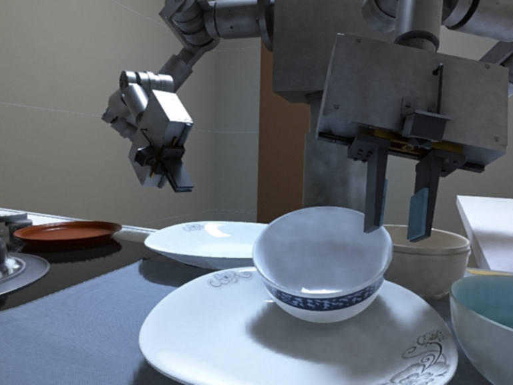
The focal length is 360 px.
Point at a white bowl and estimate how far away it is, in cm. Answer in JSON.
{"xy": [300, 273], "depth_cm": 35.4}
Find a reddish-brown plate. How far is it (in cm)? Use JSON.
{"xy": [42, 235], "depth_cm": 57.3}
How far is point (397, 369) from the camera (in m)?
0.227
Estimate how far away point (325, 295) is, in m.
0.259
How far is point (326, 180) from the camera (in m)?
0.796
